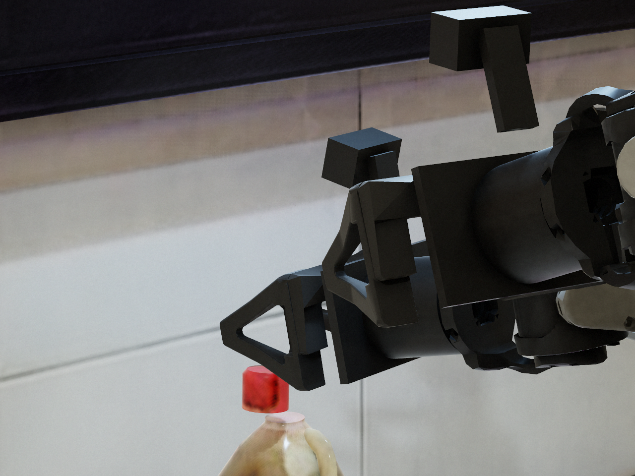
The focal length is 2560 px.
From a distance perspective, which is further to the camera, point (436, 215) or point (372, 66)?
point (372, 66)

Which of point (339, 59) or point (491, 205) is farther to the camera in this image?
point (339, 59)

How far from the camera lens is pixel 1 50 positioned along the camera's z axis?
1.441 meters

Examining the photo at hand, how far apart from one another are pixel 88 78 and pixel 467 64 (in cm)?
37.6

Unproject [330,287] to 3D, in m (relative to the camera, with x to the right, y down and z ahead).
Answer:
(0.006, 0.024, 1.235)

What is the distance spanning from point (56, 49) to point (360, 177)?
19.1 centimetres

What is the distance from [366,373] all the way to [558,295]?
5.60 inches

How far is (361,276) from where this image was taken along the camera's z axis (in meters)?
1.452

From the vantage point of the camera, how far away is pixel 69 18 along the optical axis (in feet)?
4.830

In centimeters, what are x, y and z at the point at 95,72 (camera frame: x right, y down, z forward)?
(-13.0, -9.7, 149.7)

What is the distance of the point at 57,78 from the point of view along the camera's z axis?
58.16 inches

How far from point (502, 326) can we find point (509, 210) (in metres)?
0.306

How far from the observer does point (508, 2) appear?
1744 mm

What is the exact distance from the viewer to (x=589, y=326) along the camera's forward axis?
4.436 feet

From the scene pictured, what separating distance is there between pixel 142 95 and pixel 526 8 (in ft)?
1.119

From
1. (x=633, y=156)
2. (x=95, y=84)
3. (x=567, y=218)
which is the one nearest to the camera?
(x=633, y=156)

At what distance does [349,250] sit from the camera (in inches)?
47.92

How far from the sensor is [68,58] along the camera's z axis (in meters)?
1.477

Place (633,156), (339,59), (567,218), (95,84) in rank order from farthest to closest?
1. (339,59)
2. (95,84)
3. (567,218)
4. (633,156)

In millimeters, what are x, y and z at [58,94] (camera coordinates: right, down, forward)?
(-150, -83, 1485)

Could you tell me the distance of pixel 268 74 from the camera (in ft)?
5.268

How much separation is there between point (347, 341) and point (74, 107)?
0.218 meters

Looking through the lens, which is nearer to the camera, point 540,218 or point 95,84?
point 540,218
